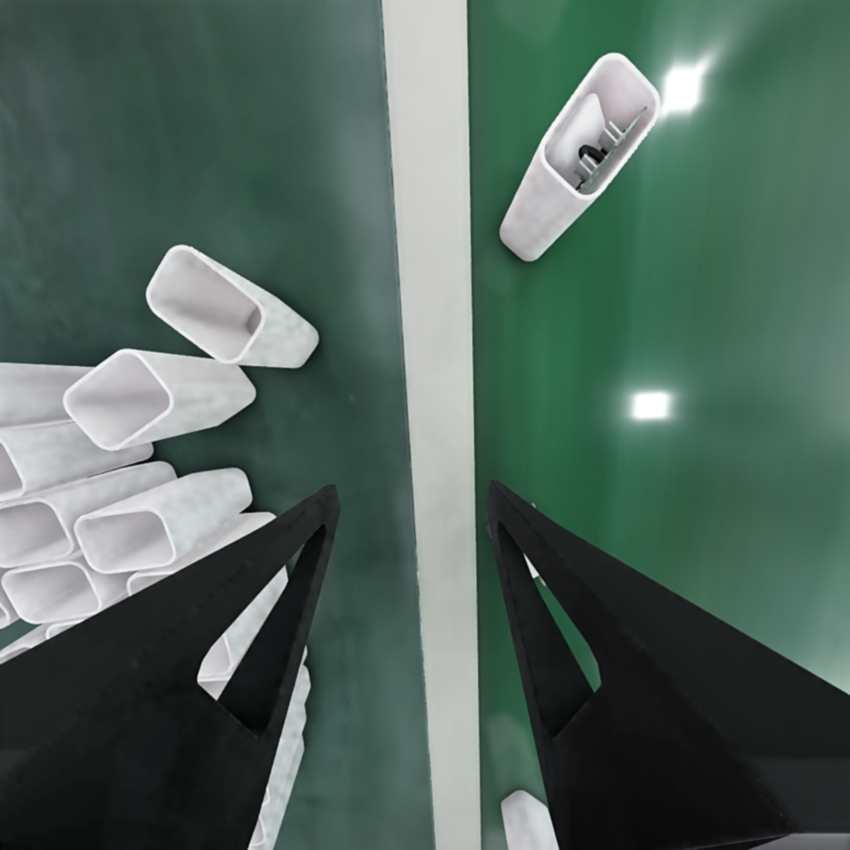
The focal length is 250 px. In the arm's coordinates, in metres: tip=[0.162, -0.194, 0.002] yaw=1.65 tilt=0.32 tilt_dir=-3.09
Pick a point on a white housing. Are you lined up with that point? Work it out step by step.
White housing: pixel (172, 398)
Where the gripper would land: (416, 450)
Error right in the image ≈ -0.098 m
Error up in the image ≈ 0.038 m
Image right, in the arm's axes = (cos(yaw), sin(yaw)) = (cos(1.65), sin(1.65)) = (-0.079, 0.997)
Image up, in the arm's axes = (-sin(yaw), cos(yaw)) = (-0.997, -0.079)
Move = error right × image right + error up × image up = -0.098 × (-0.079, 0.997) + 0.038 × (-0.997, -0.079) = (-0.030, -0.101) m
Target = tip + move = (0.162, -0.194) + (-0.030, -0.101) = (0.132, -0.295) m
Length of the move = √((-0.030)² + (-0.101)²) = 0.105 m
Lined up (within 0.02 m)? 0.105 ≥ 0.02, so no
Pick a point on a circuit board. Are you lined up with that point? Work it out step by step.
Circuit board: pixel (572, 147)
Where the gripper would land: (416, 450)
Error right in the image ≈ 0.064 m
Error up in the image ≈ 0.134 m
Image right, in the arm's axes = (cos(yaw), sin(yaw)) = (cos(1.65), sin(1.65)) = (-0.079, 0.997)
Image up, in the arm's axes = (-sin(yaw), cos(yaw)) = (-0.997, -0.079)
Move = error right × image right + error up × image up = 0.064 × (-0.079, 0.997) + 0.134 × (-0.997, -0.079) = (-0.139, 0.053) m
Target = tip + move = (0.162, -0.194) + (-0.139, 0.053) = (0.023, -0.141) m
Length of the move = √((-0.139)² + 0.053²) = 0.149 m
Lined up (within 0.02 m)? 0.149 ≥ 0.02, so no
